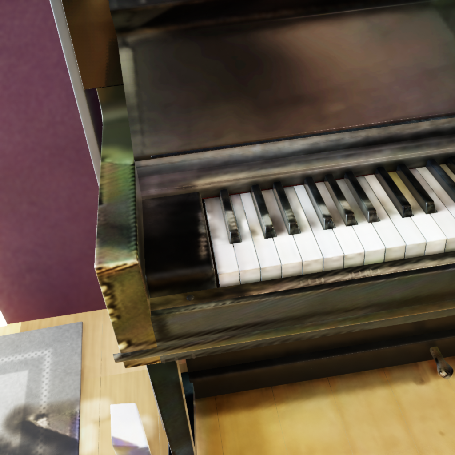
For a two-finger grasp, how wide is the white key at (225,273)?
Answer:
About 2.0 centimeters
